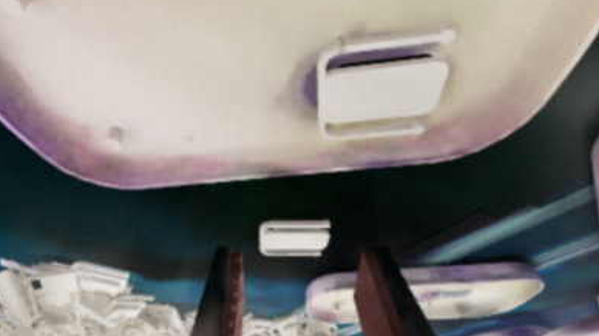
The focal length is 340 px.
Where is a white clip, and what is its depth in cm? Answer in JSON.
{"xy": [298, 241], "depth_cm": 10.1}
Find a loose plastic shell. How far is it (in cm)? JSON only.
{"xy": [507, 292], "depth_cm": 14.5}
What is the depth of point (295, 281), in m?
0.14
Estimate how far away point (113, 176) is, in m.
0.07
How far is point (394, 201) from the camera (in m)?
0.09
